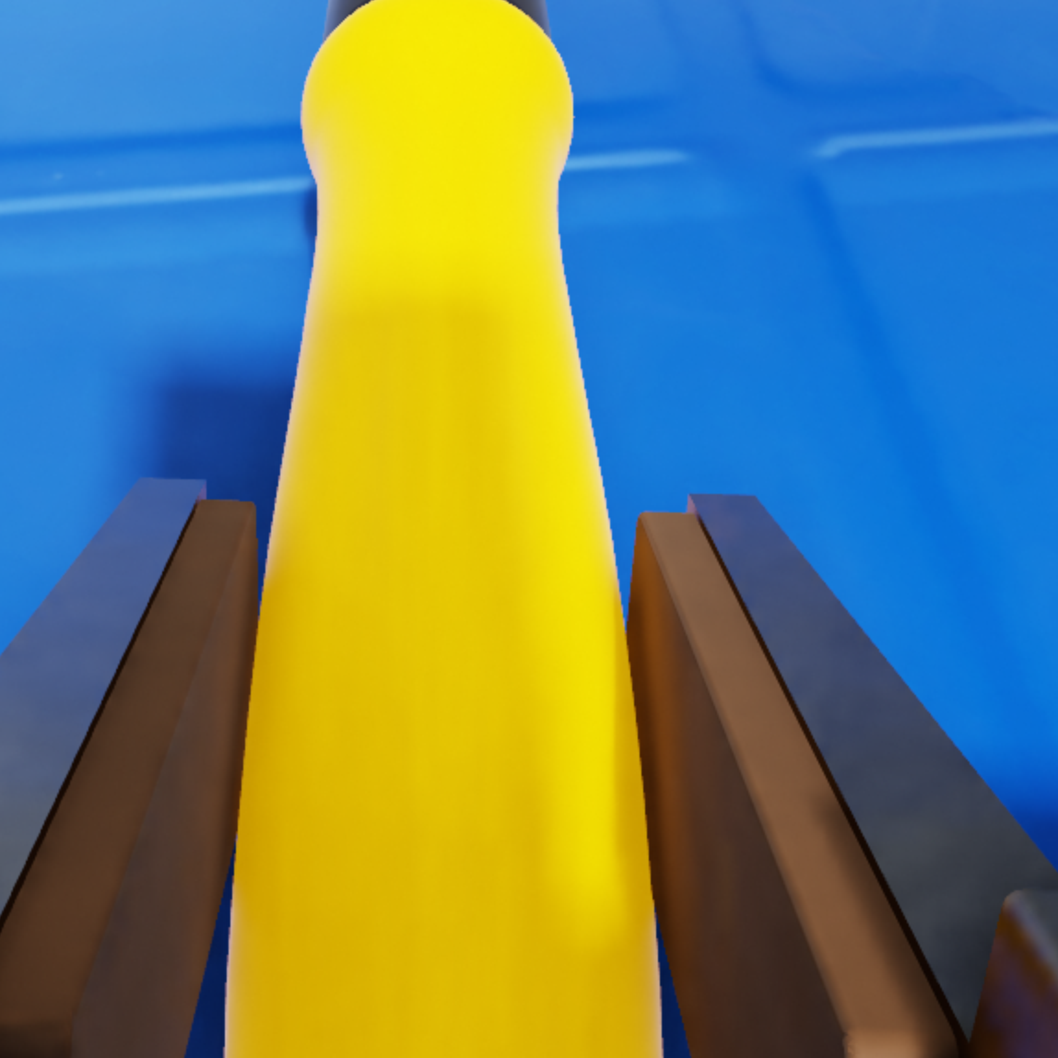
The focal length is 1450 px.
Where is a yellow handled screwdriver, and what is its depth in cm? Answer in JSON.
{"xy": [399, 714], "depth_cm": 7.0}
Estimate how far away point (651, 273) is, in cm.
14.2
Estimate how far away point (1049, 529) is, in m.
0.12
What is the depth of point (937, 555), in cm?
12.3
